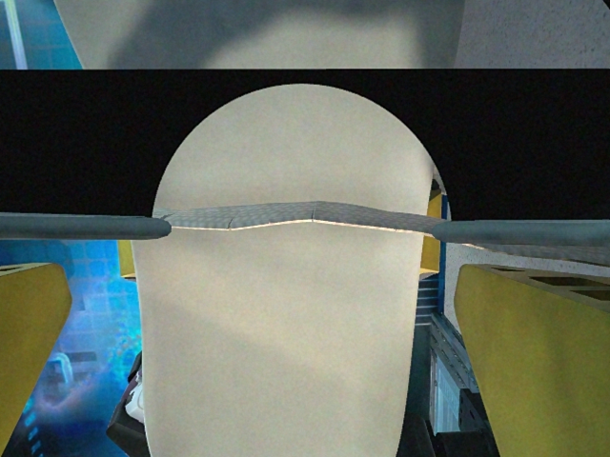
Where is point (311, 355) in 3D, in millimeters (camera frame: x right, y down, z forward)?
(2, 36, 118)

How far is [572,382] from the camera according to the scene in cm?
6.2

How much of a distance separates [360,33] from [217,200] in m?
0.054

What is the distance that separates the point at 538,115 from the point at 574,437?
0.214ft

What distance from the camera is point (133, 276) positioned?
166mm

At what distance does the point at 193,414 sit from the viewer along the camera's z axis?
0.397 feet

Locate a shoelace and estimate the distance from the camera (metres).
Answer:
(334, 210), 0.078 metres

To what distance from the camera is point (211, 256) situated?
0.111 metres

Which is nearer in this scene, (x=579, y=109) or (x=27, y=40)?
(x=579, y=109)

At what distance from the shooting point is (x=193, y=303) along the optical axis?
4.48 inches

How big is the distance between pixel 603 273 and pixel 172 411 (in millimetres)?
359

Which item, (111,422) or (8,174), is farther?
(111,422)

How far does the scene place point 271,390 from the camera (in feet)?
0.395

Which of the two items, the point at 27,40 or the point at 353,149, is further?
the point at 27,40

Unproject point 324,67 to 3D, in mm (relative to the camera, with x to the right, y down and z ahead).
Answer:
(5, -40, 101)

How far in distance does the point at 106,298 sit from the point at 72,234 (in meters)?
0.862

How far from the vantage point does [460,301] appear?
0.341ft

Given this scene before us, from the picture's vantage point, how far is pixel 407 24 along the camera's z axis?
0.099 metres
